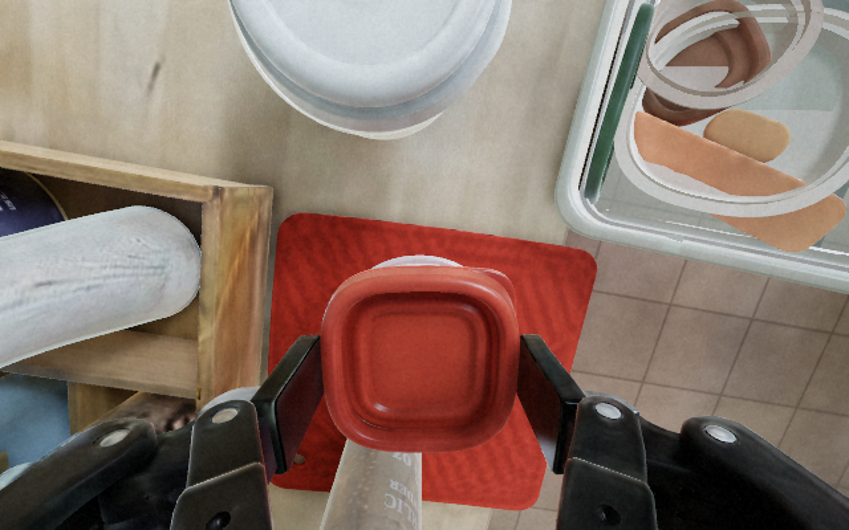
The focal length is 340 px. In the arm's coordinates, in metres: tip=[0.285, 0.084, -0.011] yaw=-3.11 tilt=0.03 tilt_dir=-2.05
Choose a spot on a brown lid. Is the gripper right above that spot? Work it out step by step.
Brown lid: pixel (740, 56)
Spot straight below the gripper: (420, 292)
Gap right in the image ≈ 0.195 m
Gap up in the image ≈ 0.139 m
Image right, in the arm's axes = (cos(yaw), sin(yaw)) = (cos(-3.11), sin(-3.11)) = (-1.000, -0.032)
Image up, in the arm's axes = (-sin(yaw), cos(yaw)) = (0.032, -1.000)
Move = gap right × image right + gap up × image up = 0.195 × (-1.000, -0.032) + 0.139 × (0.032, -1.000) = (-0.191, -0.145) m
Goal = tip + move = (0.285, 0.084) + (-0.191, -0.145) = (0.094, -0.061) m
Distance to move = √((-0.191)² + (-0.145)²) = 0.240 m
Lined up (within 0.02 m)? 0.240 ≥ 0.02, so no
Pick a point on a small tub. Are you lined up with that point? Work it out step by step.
Small tub: pixel (702, 82)
Spot straight below the gripper: (420, 292)
Gap right in the image ≈ 0.180 m
Gap up in the image ≈ 0.126 m
Image right, in the arm's axes = (cos(yaw), sin(yaw)) = (cos(-3.11), sin(-3.11)) = (-1.000, -0.032)
Image up, in the arm's axes = (-sin(yaw), cos(yaw)) = (0.032, -1.000)
Move = gap right × image right + gap up × image up = 0.180 × (-1.000, -0.032) + 0.126 × (0.032, -1.000) = (-0.176, -0.132) m
Goal = tip + move = (0.285, 0.084) + (-0.176, -0.132) = (0.109, -0.048) m
Distance to move = √((-0.176)² + (-0.132)²) = 0.220 m
Lined up (within 0.02 m)? 0.220 ≥ 0.02, so no
